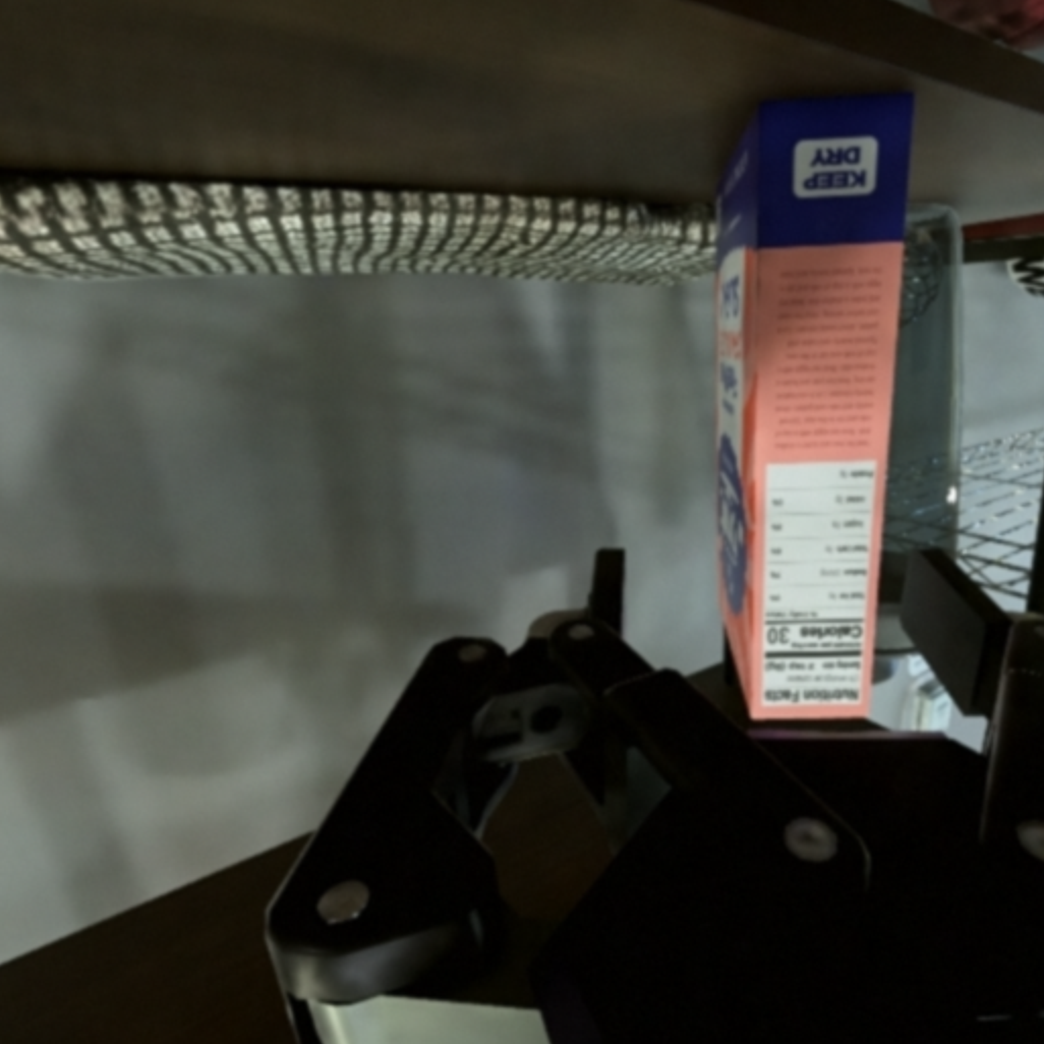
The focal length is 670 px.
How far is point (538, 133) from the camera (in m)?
0.175
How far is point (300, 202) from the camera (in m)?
0.212
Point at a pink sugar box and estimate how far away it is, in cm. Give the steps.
Pixel: (786, 255)
Opposite edges: (773, 717), (819, 97)
Size in the image = √((819 − 773)² + (717 − 97)²) = 622 px
Actual size ≈ 16.4 cm
Distance = focal length × actual size ÷ size in the image = 670 × 16.4 ÷ 622 = 17.7 cm
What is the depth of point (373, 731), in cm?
54.2
